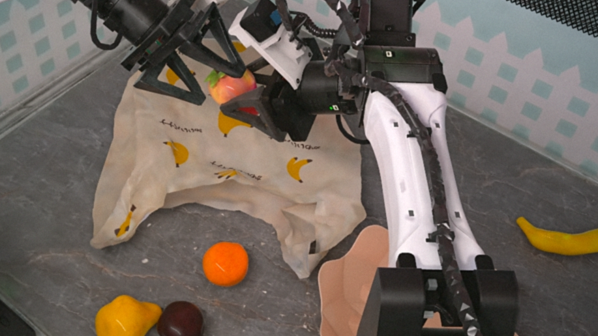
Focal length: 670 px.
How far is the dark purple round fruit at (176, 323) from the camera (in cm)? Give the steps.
Physical size ≈ 5.8 cm
Edge pixels: (158, 319), (203, 330)
Size in pixels = √((203 - 158)² + (330 - 319)²) = 46 px
Depth = focal length · physical size / size in pixels = 670 · 5.8 / 46 = 84.5 cm
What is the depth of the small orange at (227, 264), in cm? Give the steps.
Physical size ≈ 6.0 cm
Edge pixels: (202, 264), (248, 264)
Size in pixels = 248 - 202 = 46 px
Depth = focal length · physical size / size in pixels = 670 · 6.0 / 46 = 87.4 cm
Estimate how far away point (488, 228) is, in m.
0.996
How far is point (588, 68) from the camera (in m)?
1.010
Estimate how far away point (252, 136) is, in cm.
104.2
